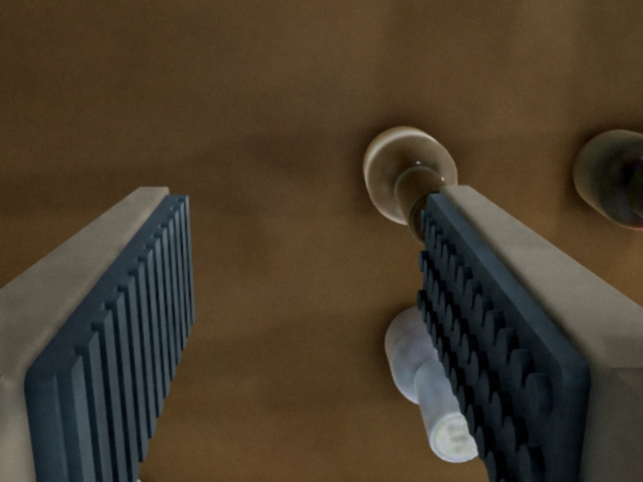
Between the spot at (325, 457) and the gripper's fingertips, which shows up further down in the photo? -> the spot at (325, 457)
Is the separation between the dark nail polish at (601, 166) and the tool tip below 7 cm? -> no
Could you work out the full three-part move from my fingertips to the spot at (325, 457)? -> 0.8 cm right, 13.6 cm down, 15.1 cm forward
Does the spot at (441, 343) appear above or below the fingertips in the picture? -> below
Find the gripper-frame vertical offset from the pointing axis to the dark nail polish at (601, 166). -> 1.1 cm down
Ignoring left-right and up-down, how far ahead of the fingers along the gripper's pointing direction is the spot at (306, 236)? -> about 15.0 cm
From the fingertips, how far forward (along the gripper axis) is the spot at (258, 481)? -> about 15.1 cm
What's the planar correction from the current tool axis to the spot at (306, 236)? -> 0.1 cm right, 4.2 cm down
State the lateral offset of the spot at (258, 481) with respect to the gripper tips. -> 1.9 cm left
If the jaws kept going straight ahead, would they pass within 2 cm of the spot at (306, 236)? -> no
